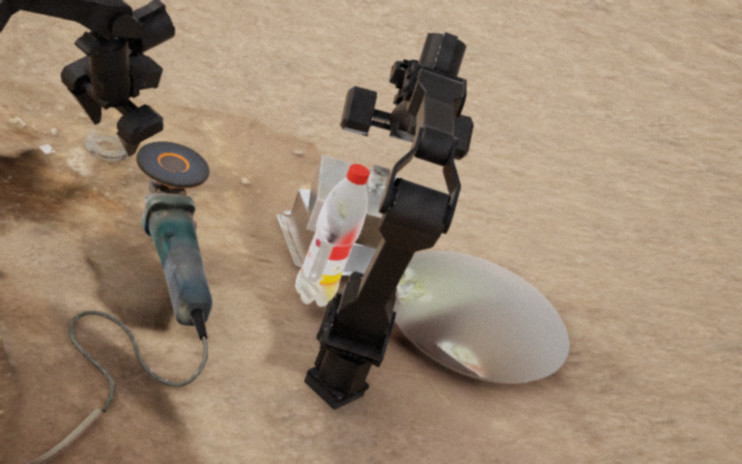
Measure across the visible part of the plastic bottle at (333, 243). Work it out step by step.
Real size ≈ 5.5 cm
Edge pixels: (314, 236), (350, 250)
Apparent size = √((350 − 314)² + (250 − 236)²) = 39 px
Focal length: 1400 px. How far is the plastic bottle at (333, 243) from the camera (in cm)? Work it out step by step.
Distance from the camera = focal length × real size / apparent size = 1400 × 5.5 / 39 = 197.4 cm
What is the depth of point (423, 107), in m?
1.744
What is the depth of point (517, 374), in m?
2.034
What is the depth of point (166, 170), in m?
2.030
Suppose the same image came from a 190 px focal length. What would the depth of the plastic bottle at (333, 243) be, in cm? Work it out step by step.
Distance from the camera = focal length × real size / apparent size = 190 × 5.5 / 39 = 26.8 cm
